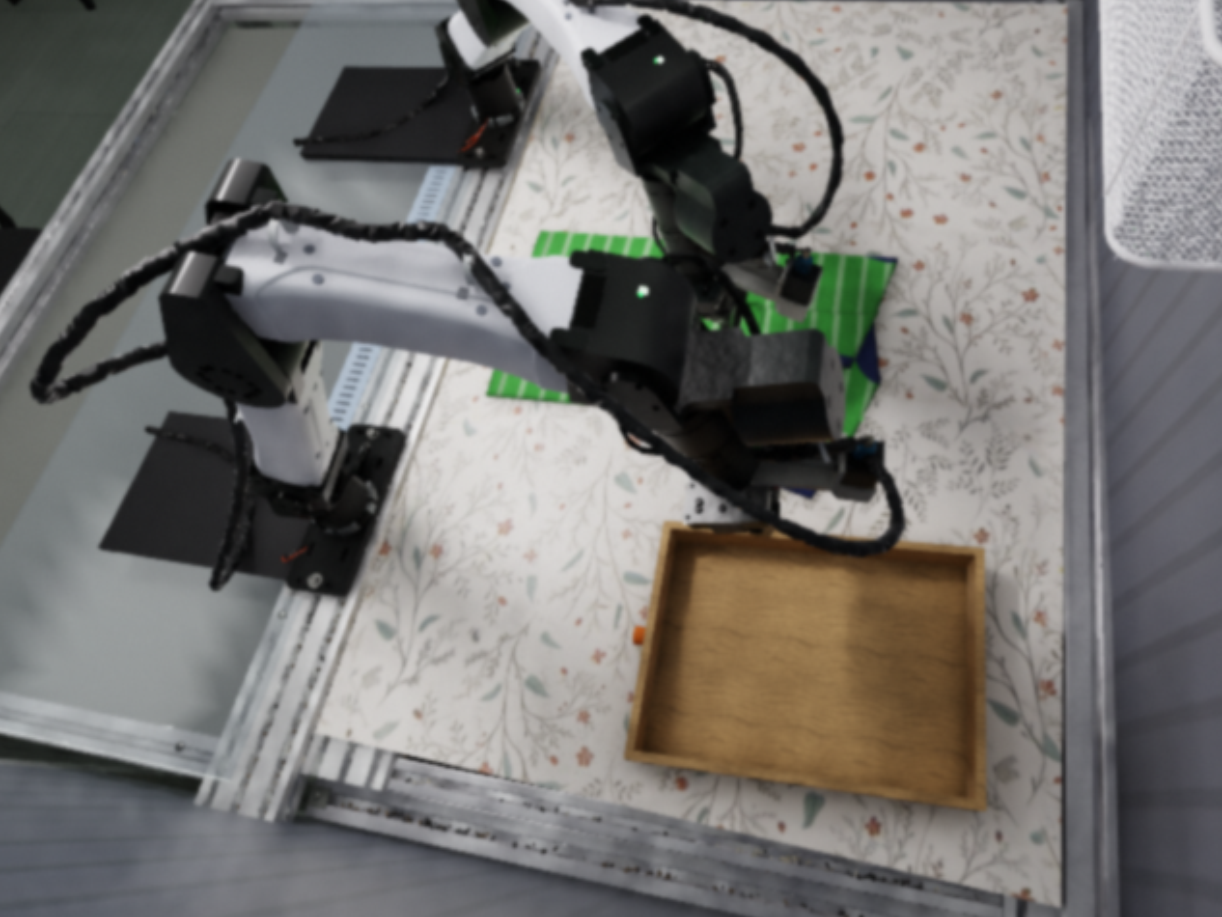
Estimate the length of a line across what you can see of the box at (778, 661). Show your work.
Physical size ≈ 30.5 cm
Edges: (641, 650), (986, 680)
Apparent size = √((986 - 641)² + (680 - 650)²) = 346 px
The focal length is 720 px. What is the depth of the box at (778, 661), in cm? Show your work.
Depth = focal length × physical size / apparent size = 720 × 30.5 / 346 = 63.5 cm
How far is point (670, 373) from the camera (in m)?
0.39
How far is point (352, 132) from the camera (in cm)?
103.4
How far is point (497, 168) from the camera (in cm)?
98.6
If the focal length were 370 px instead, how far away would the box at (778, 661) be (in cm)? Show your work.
Depth = focal length × physical size / apparent size = 370 × 30.5 / 346 = 32.6 cm
